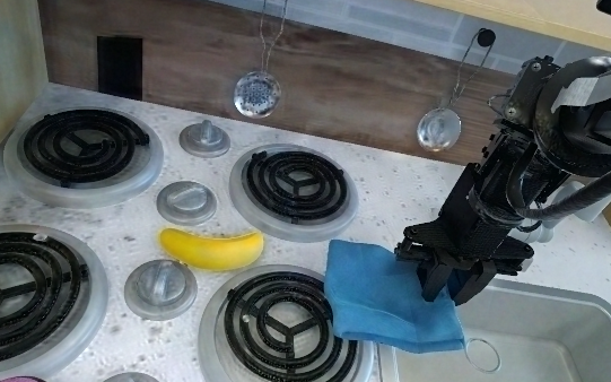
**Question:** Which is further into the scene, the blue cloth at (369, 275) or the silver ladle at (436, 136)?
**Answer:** The silver ladle.

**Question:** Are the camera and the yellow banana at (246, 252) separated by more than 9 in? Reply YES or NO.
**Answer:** YES.

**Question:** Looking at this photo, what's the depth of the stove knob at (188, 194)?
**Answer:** ~17.1 in.

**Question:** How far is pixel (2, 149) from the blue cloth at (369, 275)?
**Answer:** ~13.8 in.

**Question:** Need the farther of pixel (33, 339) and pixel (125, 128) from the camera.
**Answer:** Pixel (125, 128).

